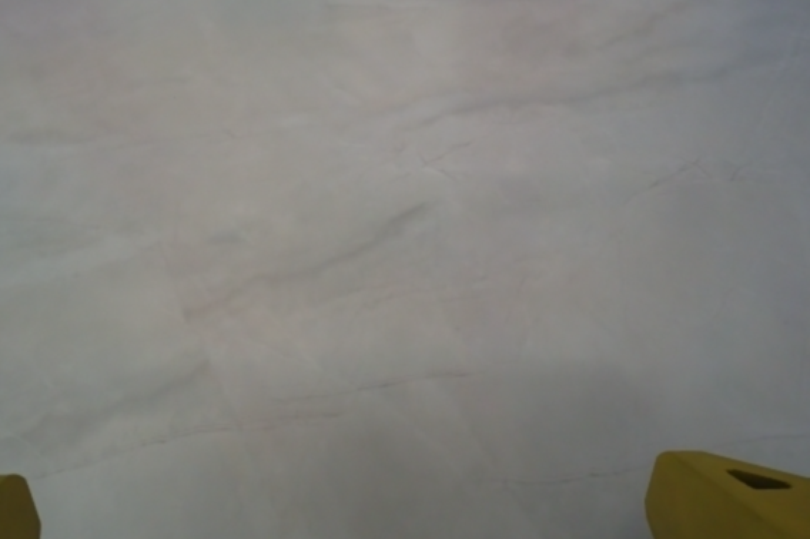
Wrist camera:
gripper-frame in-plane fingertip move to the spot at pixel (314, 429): 0.007 m left; 0.049 m down
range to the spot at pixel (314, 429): 0.176 m
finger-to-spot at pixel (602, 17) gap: 0.272 m
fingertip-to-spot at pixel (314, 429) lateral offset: 0.007 m left
